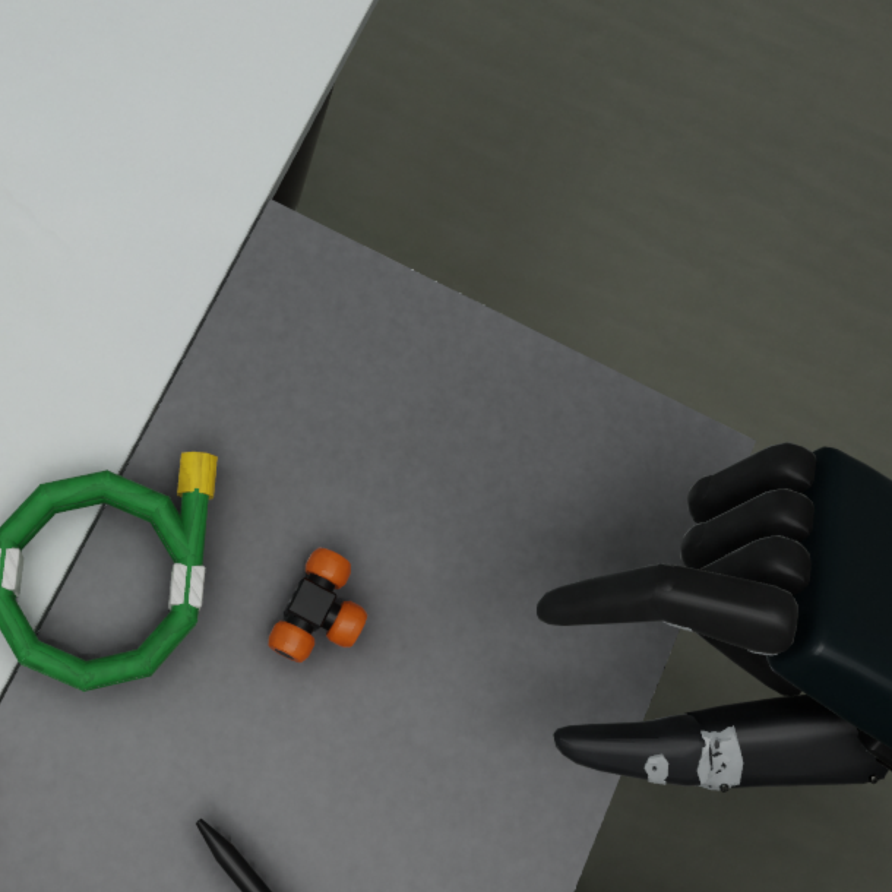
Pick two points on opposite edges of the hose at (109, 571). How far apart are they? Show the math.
Real span ≈ 8.5 cm
Edges: (88, 473), (133, 679)
Span in the image = √((133 - 88)² + (679 - 473)²) = 211 px
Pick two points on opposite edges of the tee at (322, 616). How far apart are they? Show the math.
Real span ≈ 4.6 cm
Edges: (300, 662), (350, 563)
Span in the image = √((350 - 300)² + (662 - 563)²) = 111 px
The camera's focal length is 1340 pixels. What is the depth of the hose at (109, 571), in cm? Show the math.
Distance from the camera = focal length · real span / span in the image = 1340 · 8.5 / 211 = 54.0 cm
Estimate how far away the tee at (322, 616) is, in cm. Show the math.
Distance from the camera = focal length · real span / span in the image = 1340 · 4.6 / 111 = 55.5 cm
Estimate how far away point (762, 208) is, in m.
1.454
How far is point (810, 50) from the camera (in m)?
1.505
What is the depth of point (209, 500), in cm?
56.5
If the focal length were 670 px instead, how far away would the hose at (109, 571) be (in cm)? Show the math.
Distance from the camera = focal length · real span / span in the image = 670 · 8.5 / 211 = 27.0 cm
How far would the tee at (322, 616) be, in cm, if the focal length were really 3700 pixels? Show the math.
Distance from the camera = focal length · real span / span in the image = 3700 · 4.6 / 111 = 153.3 cm
